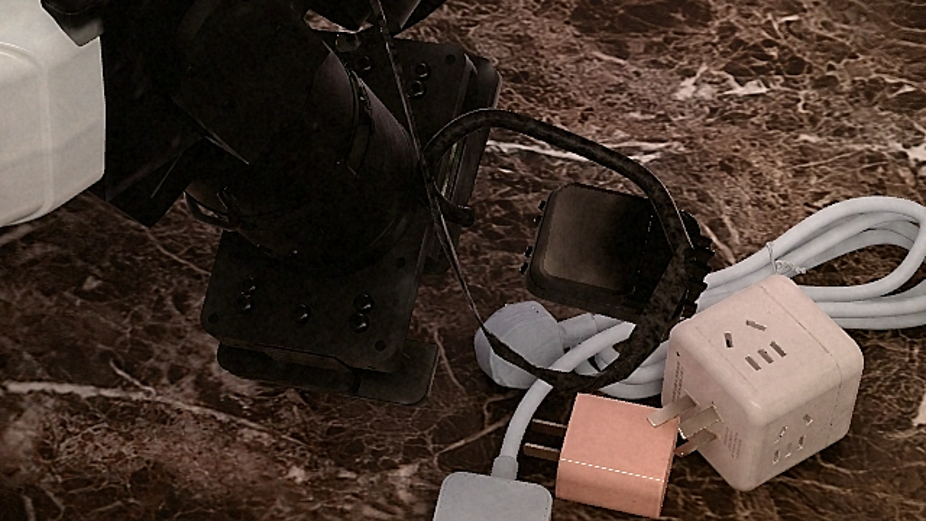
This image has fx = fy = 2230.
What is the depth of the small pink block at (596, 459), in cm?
90.0
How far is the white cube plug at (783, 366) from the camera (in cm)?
87.8
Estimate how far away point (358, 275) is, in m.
0.668
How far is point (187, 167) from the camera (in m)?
0.579
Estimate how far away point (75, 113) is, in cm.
49.5
